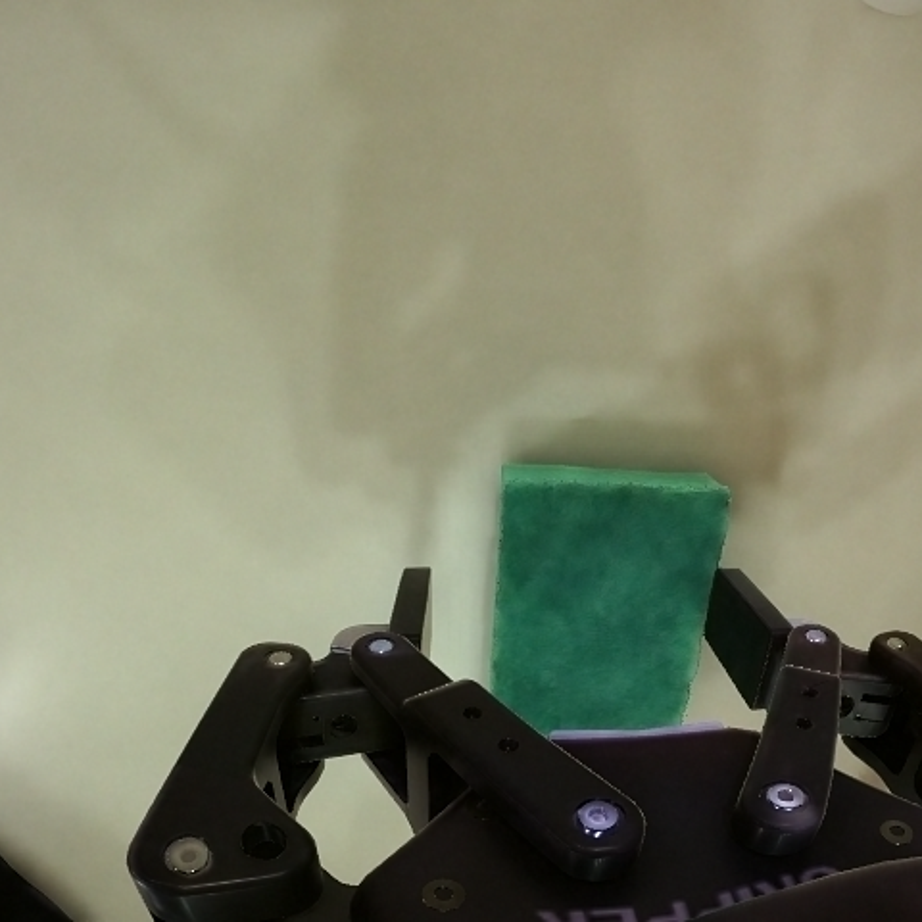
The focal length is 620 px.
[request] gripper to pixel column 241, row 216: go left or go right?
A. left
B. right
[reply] A. left
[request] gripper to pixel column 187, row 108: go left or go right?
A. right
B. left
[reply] B. left
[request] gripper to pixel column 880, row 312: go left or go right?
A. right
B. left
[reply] A. right
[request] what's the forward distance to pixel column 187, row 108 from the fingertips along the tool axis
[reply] 0.6 in
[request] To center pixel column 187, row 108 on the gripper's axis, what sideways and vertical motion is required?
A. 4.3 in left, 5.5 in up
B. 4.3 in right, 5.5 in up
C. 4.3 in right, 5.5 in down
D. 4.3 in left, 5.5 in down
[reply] A. 4.3 in left, 5.5 in up
